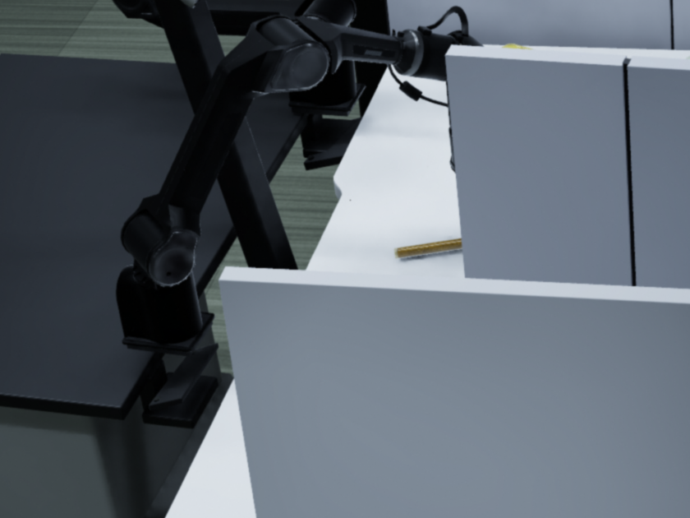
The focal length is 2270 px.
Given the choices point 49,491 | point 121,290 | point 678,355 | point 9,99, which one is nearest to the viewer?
point 678,355

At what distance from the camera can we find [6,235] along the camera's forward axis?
312.8 cm

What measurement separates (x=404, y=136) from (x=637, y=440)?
152.8cm

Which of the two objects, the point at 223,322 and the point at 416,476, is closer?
the point at 416,476

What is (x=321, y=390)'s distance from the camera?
182.5 centimetres

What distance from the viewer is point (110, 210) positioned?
3147 mm

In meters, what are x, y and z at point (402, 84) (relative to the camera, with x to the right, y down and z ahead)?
(0.074, -0.223, 2.908)

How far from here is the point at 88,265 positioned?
9.981 feet

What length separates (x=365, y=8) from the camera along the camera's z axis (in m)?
3.965

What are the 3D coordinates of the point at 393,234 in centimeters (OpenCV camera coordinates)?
(6.4, -3.2, 304.4)

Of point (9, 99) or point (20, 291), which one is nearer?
point (20, 291)

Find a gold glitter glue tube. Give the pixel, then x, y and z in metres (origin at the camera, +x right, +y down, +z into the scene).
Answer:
(425, 249), at (0.106, -0.012, 2.983)

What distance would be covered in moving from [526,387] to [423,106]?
1.591m

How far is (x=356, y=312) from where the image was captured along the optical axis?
5.820 ft

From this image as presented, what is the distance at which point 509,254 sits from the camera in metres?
2.165

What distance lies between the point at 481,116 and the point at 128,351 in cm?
91.1

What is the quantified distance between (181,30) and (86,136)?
471 mm

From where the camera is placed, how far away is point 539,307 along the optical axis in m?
1.729
